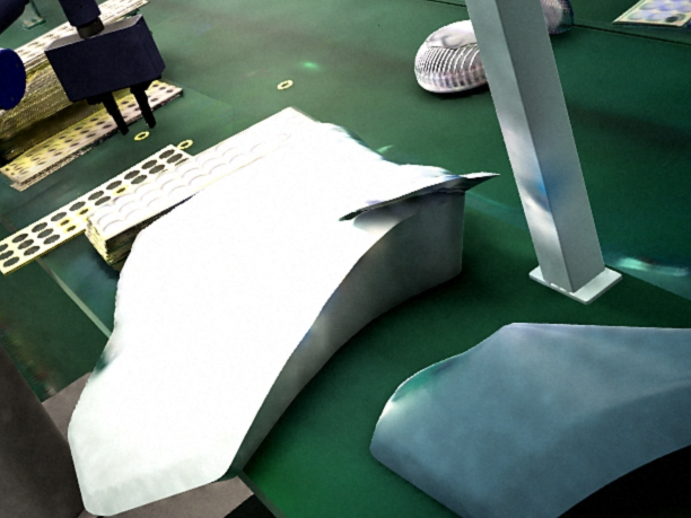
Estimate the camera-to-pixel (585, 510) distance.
~693mm.

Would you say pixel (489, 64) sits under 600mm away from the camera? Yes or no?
No.

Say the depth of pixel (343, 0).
~1778mm.

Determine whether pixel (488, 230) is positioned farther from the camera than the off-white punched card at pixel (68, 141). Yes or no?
No.

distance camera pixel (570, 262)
~876mm.

